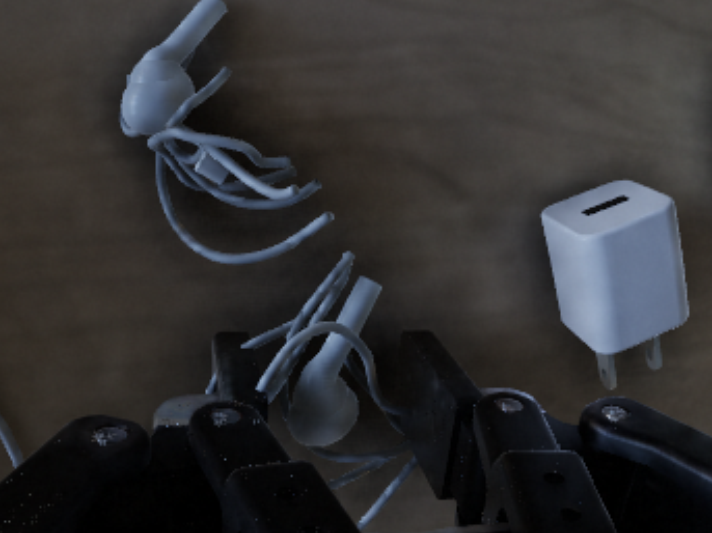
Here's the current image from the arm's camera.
Input: What's the straight distance from the small white charger seen at (613, 222) over to the white tangled strands seen at (150, 94), in mm?
Output: Around 96 millimeters.
Input: What's the straight distance from the spot at pixel (495, 5) over to the spot at pixel (146, 241), in mm?
Output: Around 91 millimeters.
Input: What's the straight distance from the spot at pixel (67, 488) over to the spot at pixel (92, 200), in mm?
Output: Around 76 millimeters.
Input: What's the straight distance from the spot at pixel (88, 258) over to the spot at pixel (451, 7), in mm?
Output: Around 95 millimeters.
Input: What's the distance to the small white charger seen at (613, 222) from the camera position, in mm?
Output: Around 157 millimeters.
Input: Let me know the depth of the white tangled strands seen at (150, 94). Answer in mm.
Output: Around 139 millimeters.
Input: Camera-to-spot at pixel (67, 488) range, in mm?
Output: Around 97 millimeters.
Input: What's the camera's distance to the spot at pixel (146, 241), in mm?
Output: Around 162 millimeters.
